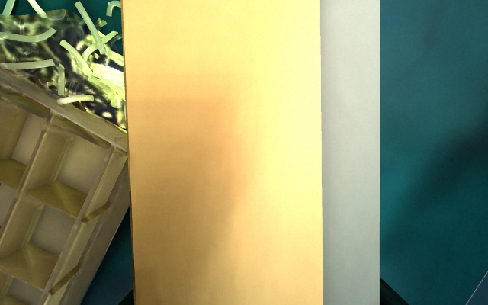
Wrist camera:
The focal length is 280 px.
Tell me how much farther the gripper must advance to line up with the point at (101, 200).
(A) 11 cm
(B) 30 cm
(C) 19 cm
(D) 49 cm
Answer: C
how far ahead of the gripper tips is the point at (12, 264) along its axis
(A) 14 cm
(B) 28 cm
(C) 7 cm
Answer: A
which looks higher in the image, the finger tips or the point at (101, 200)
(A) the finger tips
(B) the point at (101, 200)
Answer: B
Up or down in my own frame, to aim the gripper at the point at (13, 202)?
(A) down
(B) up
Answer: A
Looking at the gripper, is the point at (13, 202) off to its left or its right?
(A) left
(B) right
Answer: A
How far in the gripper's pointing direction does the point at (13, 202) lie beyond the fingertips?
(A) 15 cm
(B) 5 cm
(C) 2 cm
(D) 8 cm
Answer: A
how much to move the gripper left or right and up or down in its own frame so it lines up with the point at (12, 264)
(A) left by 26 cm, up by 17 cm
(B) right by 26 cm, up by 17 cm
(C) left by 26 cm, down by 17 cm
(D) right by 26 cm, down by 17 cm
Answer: C
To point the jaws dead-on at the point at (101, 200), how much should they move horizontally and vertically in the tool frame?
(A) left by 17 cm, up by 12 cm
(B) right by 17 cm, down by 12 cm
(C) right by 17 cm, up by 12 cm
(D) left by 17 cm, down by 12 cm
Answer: D
